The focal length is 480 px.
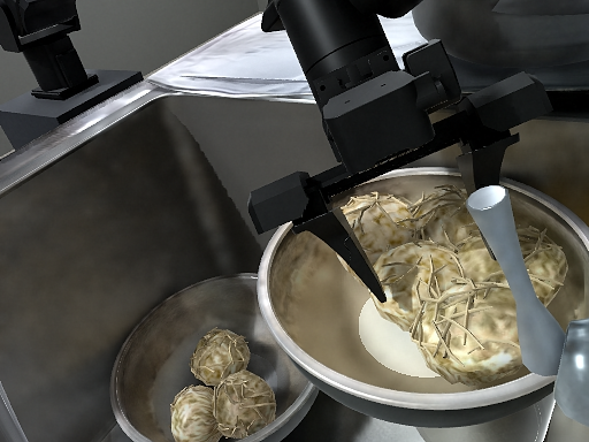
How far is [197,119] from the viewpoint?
56.5 centimetres

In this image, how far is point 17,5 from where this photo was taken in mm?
516

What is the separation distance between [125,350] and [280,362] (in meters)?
0.180

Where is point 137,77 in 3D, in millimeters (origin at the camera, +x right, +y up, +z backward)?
(-210, 192, -645)

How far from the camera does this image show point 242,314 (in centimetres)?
63.2

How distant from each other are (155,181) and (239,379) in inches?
9.75

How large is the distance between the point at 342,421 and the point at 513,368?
28.7 cm

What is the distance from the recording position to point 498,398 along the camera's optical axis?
252 millimetres

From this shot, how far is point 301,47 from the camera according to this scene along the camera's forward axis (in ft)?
0.983

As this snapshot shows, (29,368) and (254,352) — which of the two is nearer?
(29,368)

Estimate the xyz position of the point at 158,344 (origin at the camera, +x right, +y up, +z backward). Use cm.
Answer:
(-17.0, -15.4, -59.9)

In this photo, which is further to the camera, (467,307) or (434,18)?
(434,18)

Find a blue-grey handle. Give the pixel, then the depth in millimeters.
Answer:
[537,355], 145 millimeters

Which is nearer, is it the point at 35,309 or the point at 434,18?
the point at 434,18

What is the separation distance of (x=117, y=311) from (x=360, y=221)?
0.321m

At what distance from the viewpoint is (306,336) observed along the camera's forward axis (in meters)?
0.377

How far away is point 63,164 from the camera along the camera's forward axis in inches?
18.42

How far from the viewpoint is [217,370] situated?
1.754 feet
